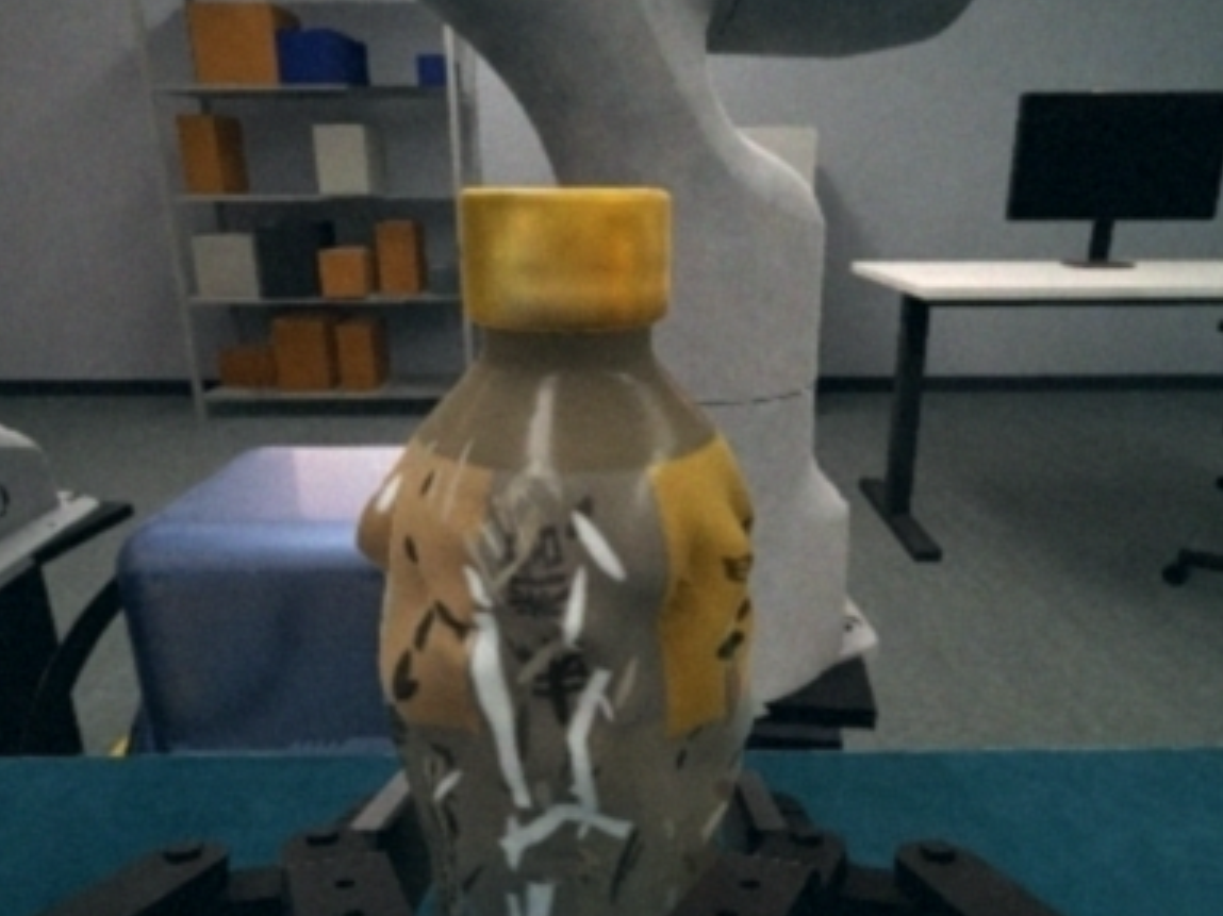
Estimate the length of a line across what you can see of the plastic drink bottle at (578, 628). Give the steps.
Physical span ~ 5.6 cm
Opposite edges: (379, 628), (753, 628)
Span in pixels = 753 - 379 = 374 px
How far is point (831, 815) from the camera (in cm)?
31.8
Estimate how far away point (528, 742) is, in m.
0.116
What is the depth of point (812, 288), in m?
0.353
